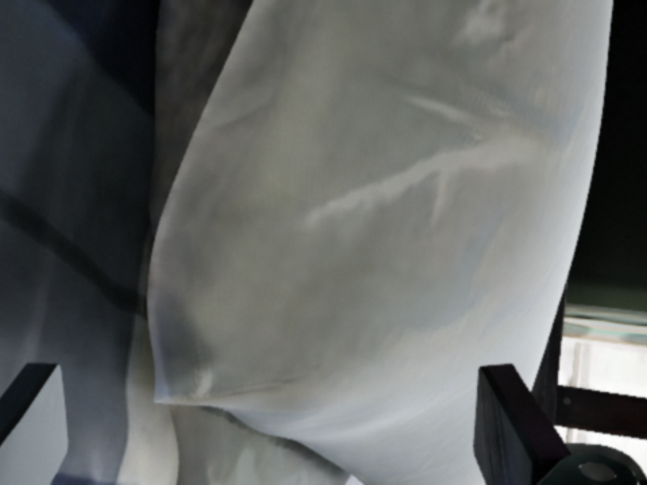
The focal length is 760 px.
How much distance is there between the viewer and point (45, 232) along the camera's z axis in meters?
0.271

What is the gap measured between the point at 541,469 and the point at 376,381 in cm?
12.6

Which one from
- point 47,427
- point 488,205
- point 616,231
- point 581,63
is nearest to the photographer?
point 47,427

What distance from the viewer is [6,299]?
0.247 meters

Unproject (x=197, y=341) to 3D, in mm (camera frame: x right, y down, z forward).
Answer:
(-34, 27, 204)

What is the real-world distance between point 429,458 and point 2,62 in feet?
0.929

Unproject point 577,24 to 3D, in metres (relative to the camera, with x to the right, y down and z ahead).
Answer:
(0.120, -0.102, 0.362)

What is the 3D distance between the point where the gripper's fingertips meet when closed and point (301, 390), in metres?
0.045

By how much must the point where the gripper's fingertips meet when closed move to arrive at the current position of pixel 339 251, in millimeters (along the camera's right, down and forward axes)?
(16, -28, 63)

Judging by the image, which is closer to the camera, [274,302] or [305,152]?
[274,302]

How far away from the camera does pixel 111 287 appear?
327 millimetres

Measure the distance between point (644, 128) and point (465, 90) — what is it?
1557 millimetres

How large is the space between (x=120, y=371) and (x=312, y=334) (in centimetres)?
13.9

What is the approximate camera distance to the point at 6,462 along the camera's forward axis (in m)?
0.127

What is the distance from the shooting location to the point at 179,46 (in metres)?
0.332

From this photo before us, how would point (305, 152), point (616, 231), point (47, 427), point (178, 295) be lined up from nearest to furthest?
point (47, 427), point (178, 295), point (305, 152), point (616, 231)

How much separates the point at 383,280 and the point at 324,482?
23.9 cm

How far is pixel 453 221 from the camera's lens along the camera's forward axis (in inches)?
10.96

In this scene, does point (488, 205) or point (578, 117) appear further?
point (578, 117)

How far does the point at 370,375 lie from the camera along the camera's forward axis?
24.3cm

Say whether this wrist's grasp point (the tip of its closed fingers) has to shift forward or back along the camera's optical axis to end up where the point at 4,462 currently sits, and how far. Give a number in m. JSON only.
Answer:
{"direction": "back", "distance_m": 0.048}

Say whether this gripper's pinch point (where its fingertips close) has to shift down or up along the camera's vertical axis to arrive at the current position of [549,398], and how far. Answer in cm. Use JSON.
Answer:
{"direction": "down", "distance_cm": 26.5}

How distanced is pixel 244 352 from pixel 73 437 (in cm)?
11.3

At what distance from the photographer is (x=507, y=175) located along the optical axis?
0.306 m

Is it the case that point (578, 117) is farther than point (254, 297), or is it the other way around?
point (578, 117)

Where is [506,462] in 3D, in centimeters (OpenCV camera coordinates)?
(3.3, 4.0, 13.9)

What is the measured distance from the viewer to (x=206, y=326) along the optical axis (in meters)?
0.207
